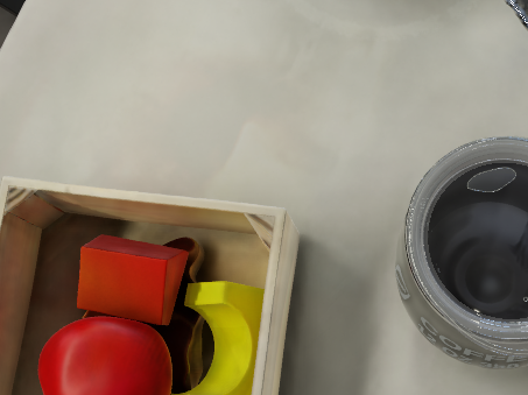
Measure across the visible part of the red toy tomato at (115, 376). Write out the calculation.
Actual size ≈ 5.9 cm
Endpoints: (38, 376), (172, 376)
Apparent size = 172 − 38 = 134 px
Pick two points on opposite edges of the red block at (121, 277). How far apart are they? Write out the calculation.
Actual size ≈ 4.8 cm
Endpoints: (80, 269), (178, 288)
Apparent size = √((178 − 80)² + (288 − 269)²) = 100 px
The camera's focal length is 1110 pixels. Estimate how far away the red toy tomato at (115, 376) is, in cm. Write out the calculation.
Distance from the camera = focal length × actual size ÷ apparent size = 1110 × 5.9 ÷ 134 = 48.9 cm
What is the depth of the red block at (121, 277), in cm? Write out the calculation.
Distance from the camera = focal length × actual size ÷ apparent size = 1110 × 4.8 ÷ 100 = 53.3 cm
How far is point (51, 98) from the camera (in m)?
0.589
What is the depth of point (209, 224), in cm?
54.0
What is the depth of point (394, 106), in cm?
57.2
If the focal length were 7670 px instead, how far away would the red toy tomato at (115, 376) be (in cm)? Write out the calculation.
Distance from the camera = focal length × actual size ÷ apparent size = 7670 × 5.9 ÷ 134 = 337.7 cm
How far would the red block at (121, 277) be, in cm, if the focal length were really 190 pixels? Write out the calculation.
Distance from the camera = focal length × actual size ÷ apparent size = 190 × 4.8 ÷ 100 = 9.1 cm
